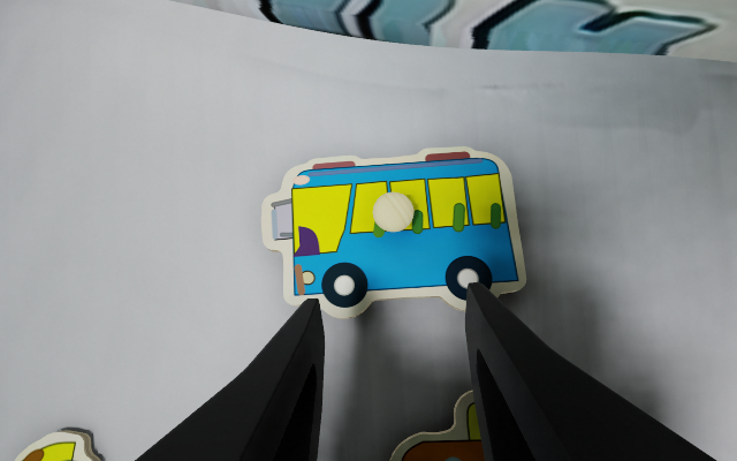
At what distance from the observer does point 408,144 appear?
0.543ft

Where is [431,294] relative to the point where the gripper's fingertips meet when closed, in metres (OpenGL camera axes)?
(0.013, -0.001, -0.034)

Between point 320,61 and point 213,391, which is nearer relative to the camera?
point 213,391

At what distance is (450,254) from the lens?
15.1cm

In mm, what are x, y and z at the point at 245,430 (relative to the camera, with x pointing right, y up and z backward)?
(-16, -27, -65)

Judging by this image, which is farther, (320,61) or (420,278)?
(320,61)

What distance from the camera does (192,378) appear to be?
148 millimetres

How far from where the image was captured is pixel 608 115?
0.165 metres

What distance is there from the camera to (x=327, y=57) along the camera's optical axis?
6.93 inches

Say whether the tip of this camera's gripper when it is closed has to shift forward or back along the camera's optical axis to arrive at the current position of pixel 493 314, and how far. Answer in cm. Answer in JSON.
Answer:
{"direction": "back", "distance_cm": 2.4}

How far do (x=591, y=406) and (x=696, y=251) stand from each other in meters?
0.119

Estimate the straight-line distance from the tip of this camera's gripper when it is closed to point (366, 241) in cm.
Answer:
4.2

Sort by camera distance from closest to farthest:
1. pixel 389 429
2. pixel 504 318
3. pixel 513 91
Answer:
pixel 504 318 < pixel 389 429 < pixel 513 91

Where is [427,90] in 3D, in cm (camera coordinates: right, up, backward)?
(2.1, 4.9, -17.1)

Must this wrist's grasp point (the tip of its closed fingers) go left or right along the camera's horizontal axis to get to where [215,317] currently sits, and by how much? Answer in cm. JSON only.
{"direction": "left", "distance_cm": 5.4}

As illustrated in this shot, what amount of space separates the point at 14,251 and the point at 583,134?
0.195 meters

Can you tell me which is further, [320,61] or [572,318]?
[320,61]

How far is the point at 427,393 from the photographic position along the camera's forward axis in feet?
0.473

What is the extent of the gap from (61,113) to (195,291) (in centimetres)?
8.5

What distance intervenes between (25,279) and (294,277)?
9.0cm

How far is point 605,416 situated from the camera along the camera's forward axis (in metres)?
0.059

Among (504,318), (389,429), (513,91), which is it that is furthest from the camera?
(513,91)

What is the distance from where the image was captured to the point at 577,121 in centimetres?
16.5

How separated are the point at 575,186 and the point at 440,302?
59 millimetres

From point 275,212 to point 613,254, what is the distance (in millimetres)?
109

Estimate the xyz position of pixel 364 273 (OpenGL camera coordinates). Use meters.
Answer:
(-0.001, -0.013, -0.151)

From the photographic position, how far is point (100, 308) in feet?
0.509
